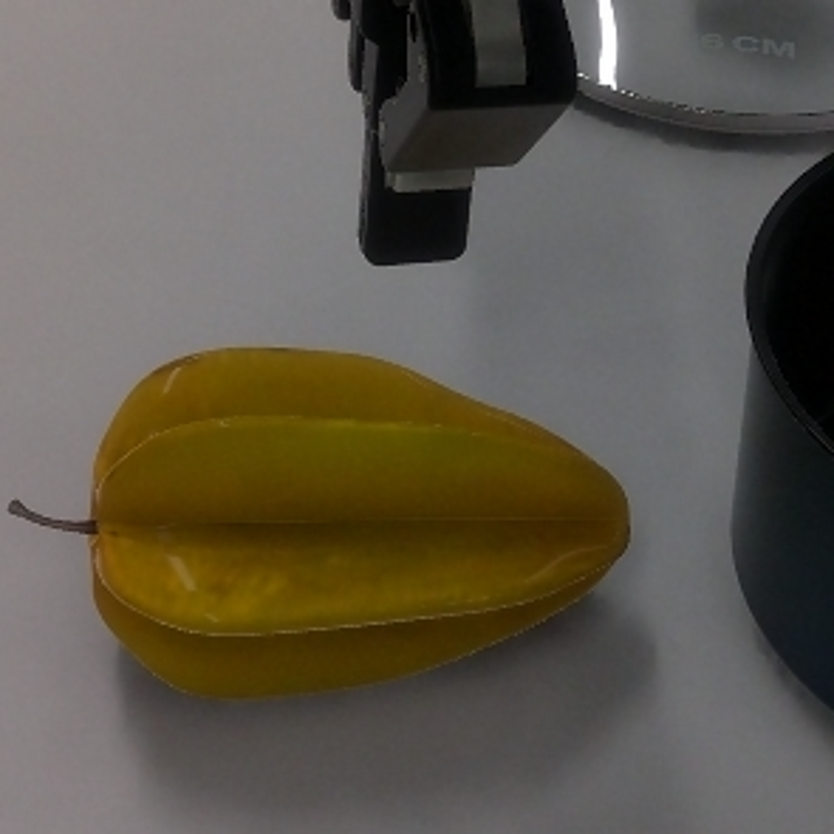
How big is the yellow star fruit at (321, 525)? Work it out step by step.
Real size ≈ 9.8 cm
Endpoints: (159, 678), (463, 393)
Size in pixels = √((463 - 159)² + (678 - 393)²) = 417 px
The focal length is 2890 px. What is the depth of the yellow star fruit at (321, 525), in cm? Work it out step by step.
Distance = focal length × real size / size in pixels = 2890 × 9.8 / 417 = 67.9 cm
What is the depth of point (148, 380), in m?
0.673
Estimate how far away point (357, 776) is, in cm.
67.1
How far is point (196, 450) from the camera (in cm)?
64.3
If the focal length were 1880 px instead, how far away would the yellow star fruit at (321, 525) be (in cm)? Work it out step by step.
Distance = focal length × real size / size in pixels = 1880 × 9.8 / 417 = 44.2 cm
